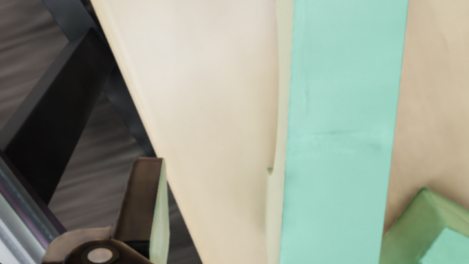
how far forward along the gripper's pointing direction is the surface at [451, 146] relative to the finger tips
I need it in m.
0.148 m.
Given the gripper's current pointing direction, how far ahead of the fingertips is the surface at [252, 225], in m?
0.147 m.
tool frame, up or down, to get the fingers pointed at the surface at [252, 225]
Down.
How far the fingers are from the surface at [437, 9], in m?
0.162 m.
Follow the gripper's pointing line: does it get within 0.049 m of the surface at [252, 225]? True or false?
False.
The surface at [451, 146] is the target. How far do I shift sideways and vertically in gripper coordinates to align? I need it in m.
Right: 0.076 m and down: 0.059 m.
